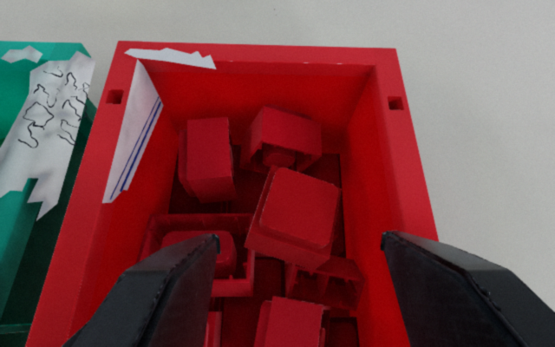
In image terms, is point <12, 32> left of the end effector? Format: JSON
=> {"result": true}
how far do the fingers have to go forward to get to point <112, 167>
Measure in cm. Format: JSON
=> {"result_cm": 3.3}
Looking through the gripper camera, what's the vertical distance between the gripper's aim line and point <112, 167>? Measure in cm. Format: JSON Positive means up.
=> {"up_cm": 0.9}
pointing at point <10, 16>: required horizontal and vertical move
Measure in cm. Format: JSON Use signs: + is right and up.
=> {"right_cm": -22.0, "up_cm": 7.2}
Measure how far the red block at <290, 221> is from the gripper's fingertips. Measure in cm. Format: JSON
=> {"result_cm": 3.4}
